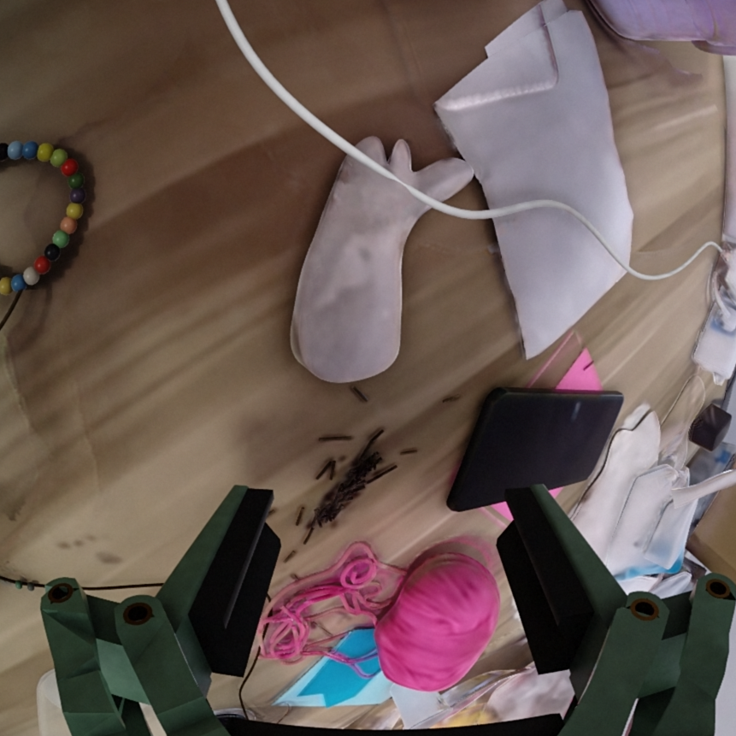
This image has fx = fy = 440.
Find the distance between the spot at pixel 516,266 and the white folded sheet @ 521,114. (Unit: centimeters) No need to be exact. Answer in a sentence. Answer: A string stretched from the spot at pixel 516,266 to the white folded sheet @ 521,114 would measure 7cm.
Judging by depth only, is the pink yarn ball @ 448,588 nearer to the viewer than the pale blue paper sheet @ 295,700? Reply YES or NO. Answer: YES
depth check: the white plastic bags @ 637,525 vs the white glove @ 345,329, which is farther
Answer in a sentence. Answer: Comparing how far the white plastic bags @ 637,525 and the white glove @ 345,329 are from the camera, the farther is the white plastic bags.
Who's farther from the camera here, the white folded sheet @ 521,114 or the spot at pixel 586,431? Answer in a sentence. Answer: Between the white folded sheet @ 521,114 and the spot at pixel 586,431, the one lying at greater depth is the spot at pixel 586,431.
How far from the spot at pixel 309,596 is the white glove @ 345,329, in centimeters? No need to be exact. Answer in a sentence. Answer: The estimated distance from the spot at pixel 309,596 to the white glove @ 345,329 is 16cm.
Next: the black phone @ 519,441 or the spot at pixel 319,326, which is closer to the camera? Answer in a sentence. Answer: Of the two, the black phone @ 519,441 and the spot at pixel 319,326, the one nearest the camera is the spot at pixel 319,326.
